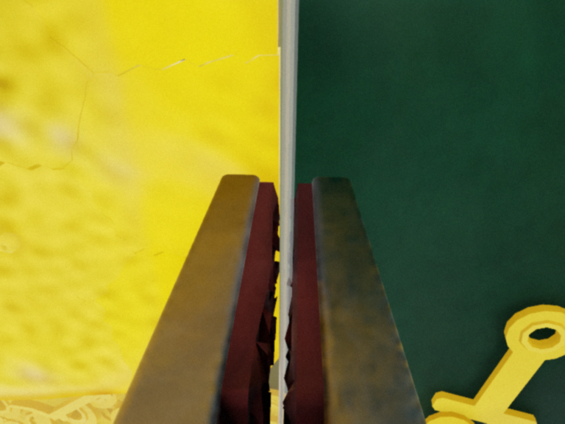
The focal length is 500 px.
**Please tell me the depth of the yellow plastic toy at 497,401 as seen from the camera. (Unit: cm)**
16.1

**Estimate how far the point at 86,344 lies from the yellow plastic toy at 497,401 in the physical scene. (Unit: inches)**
5.1

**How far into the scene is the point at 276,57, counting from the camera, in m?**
0.068

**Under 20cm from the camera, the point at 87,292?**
Yes.

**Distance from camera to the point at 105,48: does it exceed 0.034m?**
Yes.

